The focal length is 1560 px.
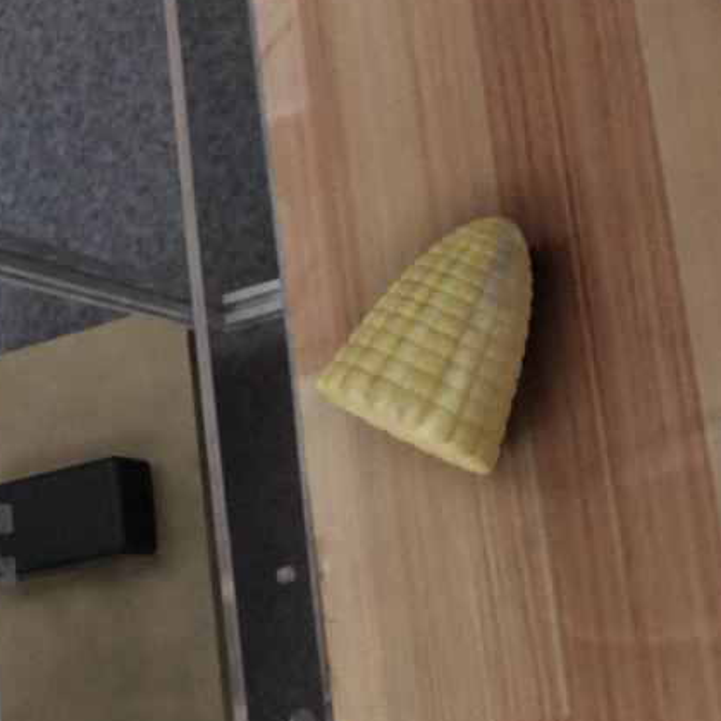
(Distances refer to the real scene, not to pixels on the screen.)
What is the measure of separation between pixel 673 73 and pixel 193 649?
718 mm

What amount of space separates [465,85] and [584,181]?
3.1 cm

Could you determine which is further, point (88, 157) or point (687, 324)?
point (88, 157)

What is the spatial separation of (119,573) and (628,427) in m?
0.745

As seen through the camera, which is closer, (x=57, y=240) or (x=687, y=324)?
(x=687, y=324)

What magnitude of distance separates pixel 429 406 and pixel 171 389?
73.1 cm

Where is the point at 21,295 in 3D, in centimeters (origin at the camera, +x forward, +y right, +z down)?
(116.7, -25.5, -4.9)

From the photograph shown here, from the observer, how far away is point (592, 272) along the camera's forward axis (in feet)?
0.875

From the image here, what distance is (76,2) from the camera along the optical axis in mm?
1180

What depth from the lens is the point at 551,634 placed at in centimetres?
26.2

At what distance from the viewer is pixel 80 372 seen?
1.008 metres

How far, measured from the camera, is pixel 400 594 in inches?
10.93

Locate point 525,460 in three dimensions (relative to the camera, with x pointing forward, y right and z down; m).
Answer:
(0.268, 0.028, 0.017)

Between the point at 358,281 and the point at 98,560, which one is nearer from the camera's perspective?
the point at 358,281

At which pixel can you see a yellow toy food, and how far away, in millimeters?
[441, 374], 249 millimeters

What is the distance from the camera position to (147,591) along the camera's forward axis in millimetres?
955

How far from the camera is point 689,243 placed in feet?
0.848

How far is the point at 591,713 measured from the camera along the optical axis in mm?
256
